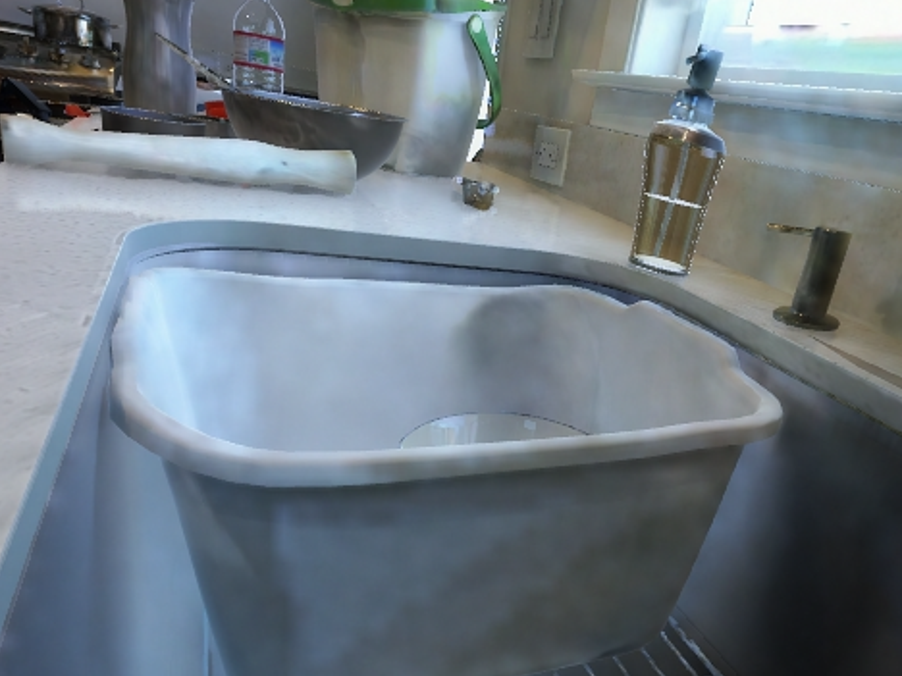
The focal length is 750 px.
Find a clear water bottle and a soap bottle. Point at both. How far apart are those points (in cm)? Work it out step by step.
Clear water bottle: pixel (261, 39), depth ~ 95.2 cm
Soap bottle: pixel (663, 247), depth ~ 64.3 cm
Offset in the image plane ~ 58.3 cm
Depth offset = 95.2 - 64.3 = 30.9 cm
Total distance = sqrt(offset in the image plane**2 + depth offset**2) = sqrt(58.3**2 + 30.9**2) = 66.0 cm
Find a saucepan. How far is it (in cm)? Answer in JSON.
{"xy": [83, 29], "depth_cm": 222.6}
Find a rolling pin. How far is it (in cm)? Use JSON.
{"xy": [149, 153], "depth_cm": 63.5}
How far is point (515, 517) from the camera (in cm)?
38.9
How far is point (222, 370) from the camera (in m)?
0.553
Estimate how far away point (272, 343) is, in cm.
57.0
